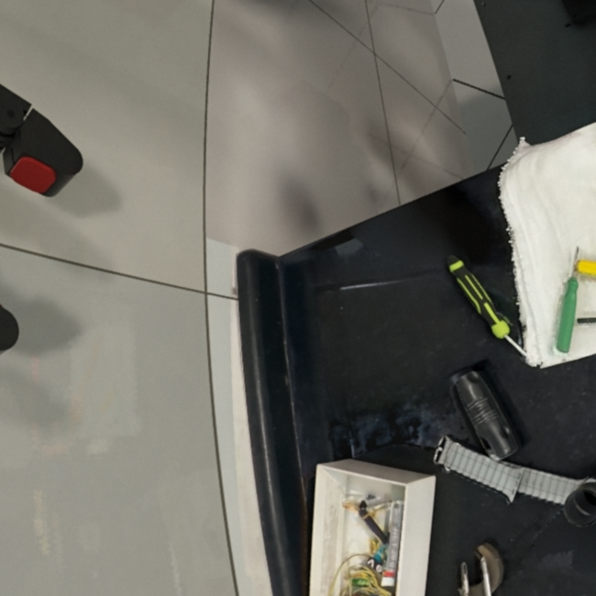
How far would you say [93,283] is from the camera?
46.0 cm

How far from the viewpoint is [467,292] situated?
44.2 centimetres

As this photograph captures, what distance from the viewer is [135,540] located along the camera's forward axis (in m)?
0.42

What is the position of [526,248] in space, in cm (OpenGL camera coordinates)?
(19.1, 3.9, -42.1)

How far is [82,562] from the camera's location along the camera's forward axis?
14.89 inches

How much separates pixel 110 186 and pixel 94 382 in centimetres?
18.6

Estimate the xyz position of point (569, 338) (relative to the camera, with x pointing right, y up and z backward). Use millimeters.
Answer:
(207, -35, -377)

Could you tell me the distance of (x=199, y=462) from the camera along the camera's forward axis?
1.626 feet

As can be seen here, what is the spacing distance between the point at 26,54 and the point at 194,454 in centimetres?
41.0

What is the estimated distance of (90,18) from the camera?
0.51 metres

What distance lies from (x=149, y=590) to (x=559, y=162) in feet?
1.68

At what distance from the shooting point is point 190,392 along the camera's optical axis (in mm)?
511

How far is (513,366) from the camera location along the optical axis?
1.375 ft

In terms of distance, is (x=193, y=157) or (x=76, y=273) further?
(x=193, y=157)

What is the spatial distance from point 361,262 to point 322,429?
0.18m

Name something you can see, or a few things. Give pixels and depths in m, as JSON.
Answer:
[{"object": "black tool stand", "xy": [591, 504], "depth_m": 0.329}, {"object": "black grooved cylinder", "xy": [480, 418], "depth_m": 0.412}]

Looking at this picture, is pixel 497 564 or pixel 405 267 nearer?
pixel 497 564
